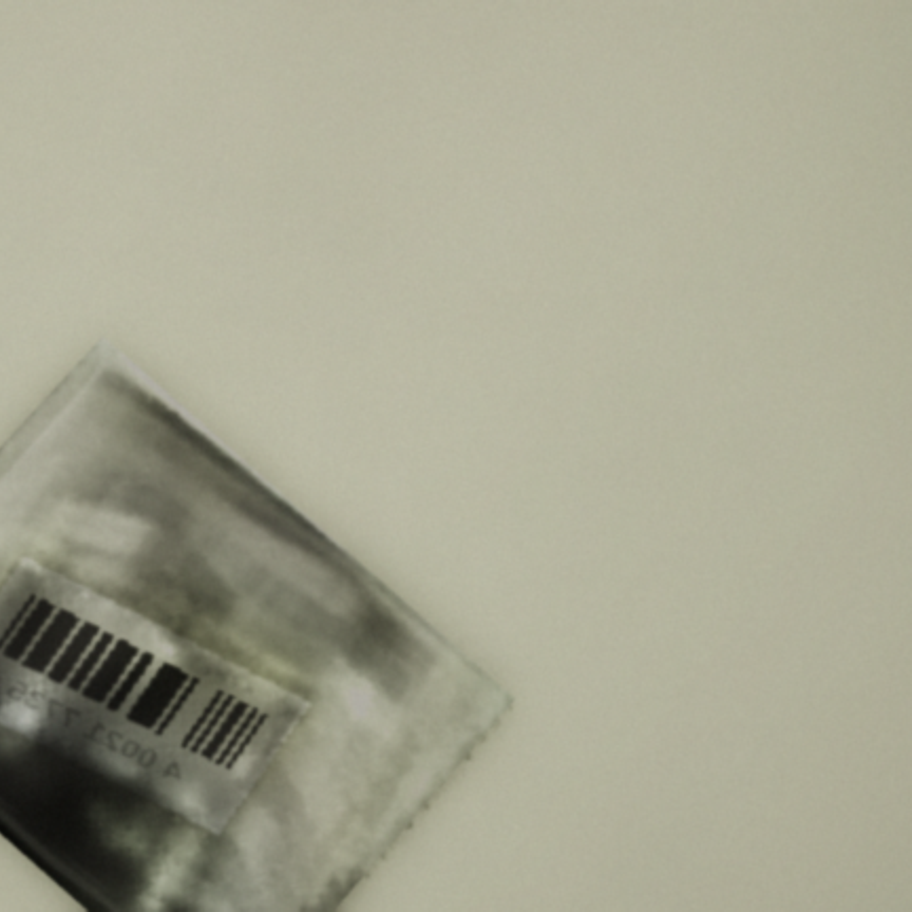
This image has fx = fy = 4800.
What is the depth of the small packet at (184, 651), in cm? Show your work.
Actual size ≈ 9.5 cm
Edges: (15, 846), (305, 515)
Apparent size = √((305 - 15)² + (846 - 515)²) = 440 px
Depth = focal length × actual size / apparent size = 4800 × 9.5 / 440 = 103.6 cm
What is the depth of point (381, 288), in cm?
105.8
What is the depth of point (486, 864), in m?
1.04
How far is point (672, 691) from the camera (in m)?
1.04
